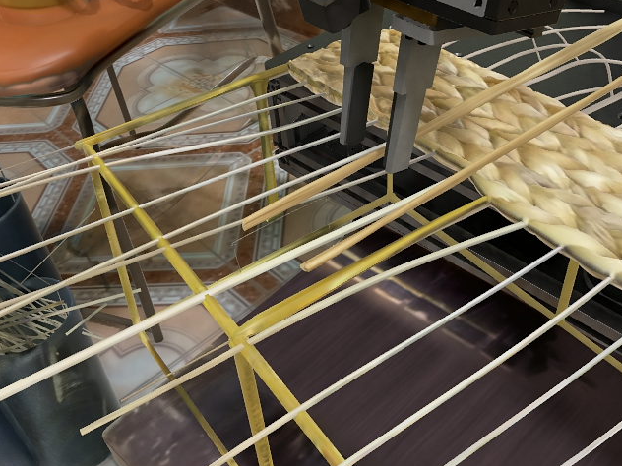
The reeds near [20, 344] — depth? I'd say 65.5 cm.
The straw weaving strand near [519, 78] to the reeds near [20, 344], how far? Best guess: 52.0 cm.
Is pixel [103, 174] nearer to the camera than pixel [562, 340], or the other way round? Pixel [103, 174], by the look of it.
